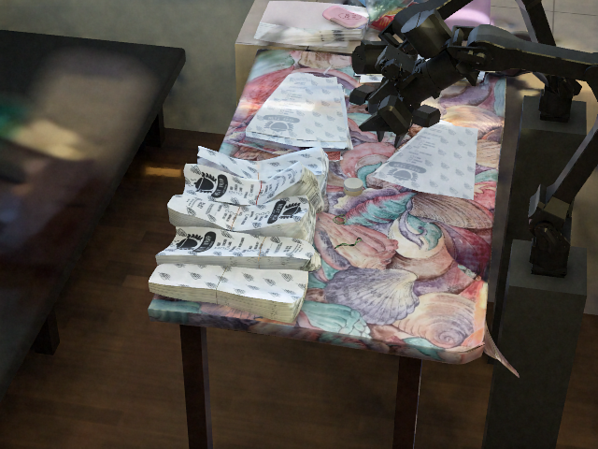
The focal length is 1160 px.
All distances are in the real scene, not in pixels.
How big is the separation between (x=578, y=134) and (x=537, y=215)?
53.0cm

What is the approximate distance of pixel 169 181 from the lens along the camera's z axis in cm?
362.0

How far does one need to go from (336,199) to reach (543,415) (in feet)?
1.945

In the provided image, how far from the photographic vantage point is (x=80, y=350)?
301.8 cm

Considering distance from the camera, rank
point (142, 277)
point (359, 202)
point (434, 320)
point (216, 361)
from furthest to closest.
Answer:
point (142, 277)
point (216, 361)
point (359, 202)
point (434, 320)

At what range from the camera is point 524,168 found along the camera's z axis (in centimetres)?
261.1

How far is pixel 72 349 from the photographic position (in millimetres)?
3021

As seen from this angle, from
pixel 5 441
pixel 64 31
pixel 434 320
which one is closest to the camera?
pixel 434 320

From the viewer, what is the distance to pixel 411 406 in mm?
2166

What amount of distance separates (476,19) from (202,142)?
1.265 metres

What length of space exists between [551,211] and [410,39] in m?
0.408

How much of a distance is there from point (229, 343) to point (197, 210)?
88.7 cm

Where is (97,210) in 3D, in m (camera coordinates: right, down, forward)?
(-0.512, -0.037, 2.959)

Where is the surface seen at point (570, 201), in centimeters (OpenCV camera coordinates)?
(47.9, -4.0, 205.3)

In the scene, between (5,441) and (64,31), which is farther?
(64,31)

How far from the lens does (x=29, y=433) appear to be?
279.0cm

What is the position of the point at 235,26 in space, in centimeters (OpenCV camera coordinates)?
(-19.4, -60.8, 358.0)

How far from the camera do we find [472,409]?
9.390 ft

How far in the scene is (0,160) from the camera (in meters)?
3.113

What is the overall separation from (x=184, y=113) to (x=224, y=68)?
0.232 meters

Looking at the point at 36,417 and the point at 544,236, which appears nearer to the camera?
the point at 544,236

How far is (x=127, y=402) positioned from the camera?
2872 mm

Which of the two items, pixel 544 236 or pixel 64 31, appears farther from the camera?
pixel 64 31
